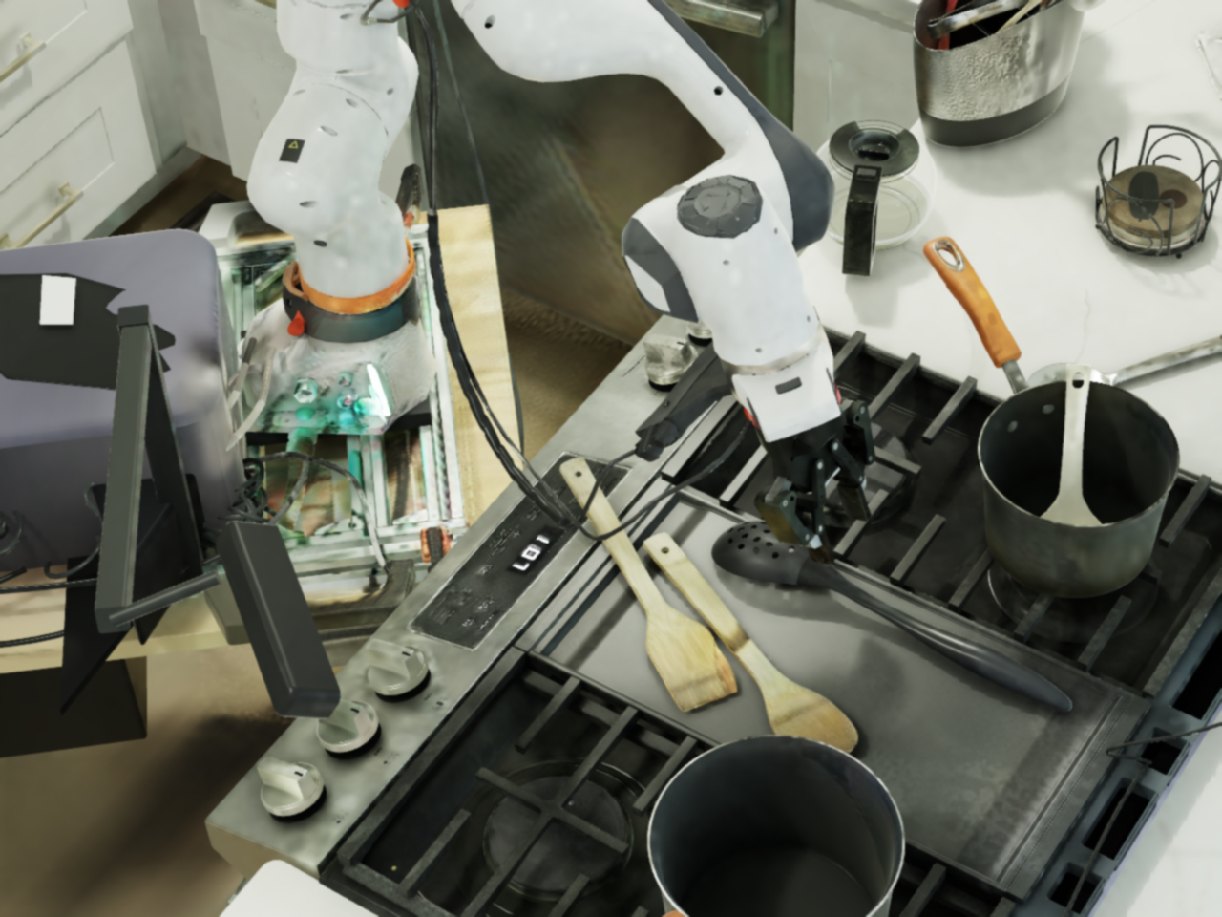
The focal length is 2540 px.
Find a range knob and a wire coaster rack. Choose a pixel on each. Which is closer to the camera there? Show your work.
Range knob: at (392, 660), depth ~ 220.5 cm
Wire coaster rack: at (1117, 244), depth ~ 254.6 cm
Comparison: 220.5 < 254.6
Answer: range knob
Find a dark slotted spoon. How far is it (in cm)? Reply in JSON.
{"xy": [945, 646], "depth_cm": 217.4}
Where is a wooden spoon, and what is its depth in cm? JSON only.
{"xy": [813, 722], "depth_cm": 214.1}
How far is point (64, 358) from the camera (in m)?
2.46
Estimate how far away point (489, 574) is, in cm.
231.8
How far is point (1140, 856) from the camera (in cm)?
207.5
